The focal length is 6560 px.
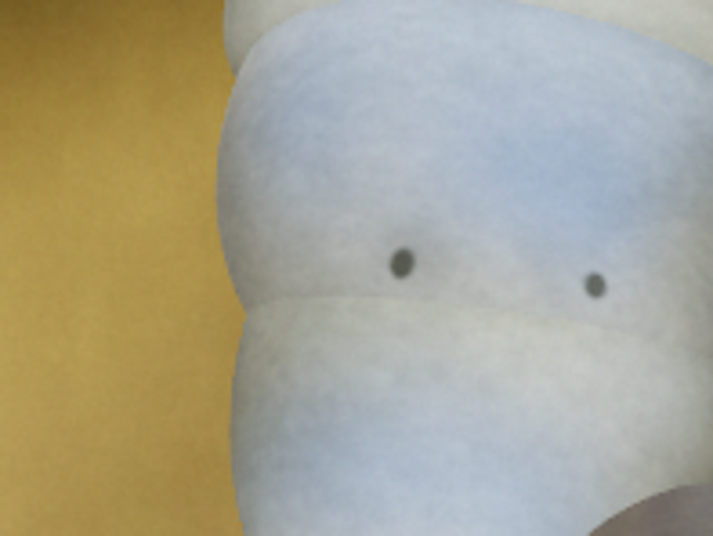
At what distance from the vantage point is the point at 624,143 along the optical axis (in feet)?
4.57

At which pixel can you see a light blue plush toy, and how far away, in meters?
(512, 197), 1.390 meters

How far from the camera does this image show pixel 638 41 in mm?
1402

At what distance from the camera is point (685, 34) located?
1.40m

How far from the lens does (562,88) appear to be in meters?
1.39

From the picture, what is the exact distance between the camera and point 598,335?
139.4 centimetres

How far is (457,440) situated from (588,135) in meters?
0.07

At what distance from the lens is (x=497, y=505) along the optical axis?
138.9 centimetres

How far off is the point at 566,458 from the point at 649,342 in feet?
0.10

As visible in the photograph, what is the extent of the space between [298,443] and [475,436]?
0.04m

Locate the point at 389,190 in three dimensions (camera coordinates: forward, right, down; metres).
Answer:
(1.400, 0.007, -0.017)

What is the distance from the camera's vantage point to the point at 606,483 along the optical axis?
4.564 feet

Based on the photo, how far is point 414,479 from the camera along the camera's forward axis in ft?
4.57

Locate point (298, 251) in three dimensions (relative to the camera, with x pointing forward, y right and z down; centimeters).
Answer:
(141.7, -1.3, -0.4)
